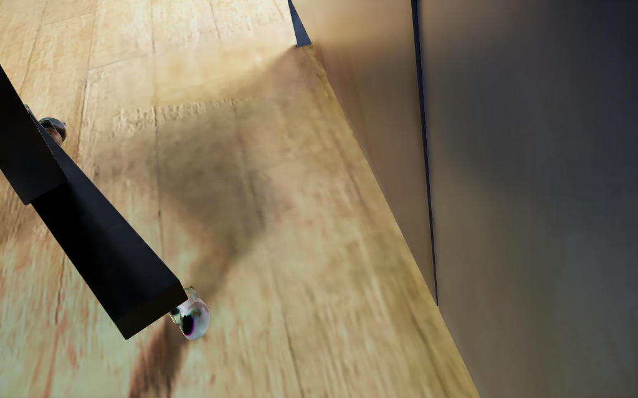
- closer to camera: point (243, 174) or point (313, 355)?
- point (313, 355)
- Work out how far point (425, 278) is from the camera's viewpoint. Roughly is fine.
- approx. 55 centimetres
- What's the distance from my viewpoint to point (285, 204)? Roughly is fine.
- approx. 84 centimetres
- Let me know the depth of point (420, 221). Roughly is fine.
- approx. 50 centimetres
